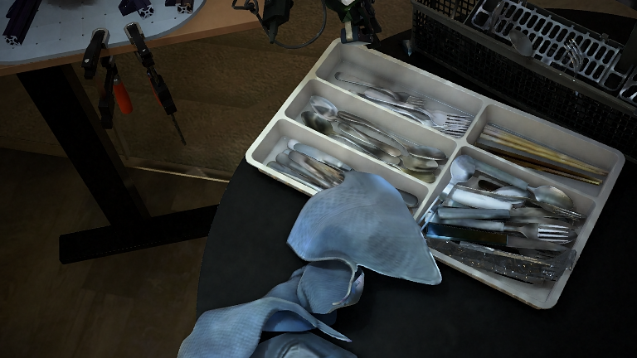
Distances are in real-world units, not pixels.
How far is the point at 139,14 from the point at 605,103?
2.552 feet

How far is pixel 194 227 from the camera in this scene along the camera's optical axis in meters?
1.968

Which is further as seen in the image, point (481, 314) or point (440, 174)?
point (440, 174)

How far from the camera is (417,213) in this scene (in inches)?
42.73

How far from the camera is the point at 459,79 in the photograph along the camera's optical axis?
4.151ft

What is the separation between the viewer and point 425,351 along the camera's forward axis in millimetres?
1020

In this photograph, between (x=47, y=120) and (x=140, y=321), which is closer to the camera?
(x=47, y=120)

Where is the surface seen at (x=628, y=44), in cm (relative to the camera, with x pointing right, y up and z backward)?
(43.9, 19.1, -106.6)

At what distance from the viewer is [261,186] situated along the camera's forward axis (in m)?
1.180

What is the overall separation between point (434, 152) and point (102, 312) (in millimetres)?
1072

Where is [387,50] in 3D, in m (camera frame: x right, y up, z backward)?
(0.121, 0.225, -1.311)

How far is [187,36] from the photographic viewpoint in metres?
1.309

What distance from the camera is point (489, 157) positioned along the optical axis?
1.129 meters

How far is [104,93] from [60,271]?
2.647 ft

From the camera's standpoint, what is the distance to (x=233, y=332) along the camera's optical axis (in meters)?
1.010

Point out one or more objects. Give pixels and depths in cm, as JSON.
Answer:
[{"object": "light blue towel", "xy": [337, 228], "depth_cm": 104.3}, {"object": "spoon", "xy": [544, 196], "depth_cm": 110.3}, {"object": "white cutlery tray", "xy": [325, 87], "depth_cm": 122.8}, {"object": "metal utensil", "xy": [371, 94], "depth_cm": 125.1}, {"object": "grey dishwasher cutlery basket", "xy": [622, 94], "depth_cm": 109.2}, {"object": "forks", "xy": [401, 97], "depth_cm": 124.7}]

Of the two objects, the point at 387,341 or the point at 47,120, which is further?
the point at 47,120

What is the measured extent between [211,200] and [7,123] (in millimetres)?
691
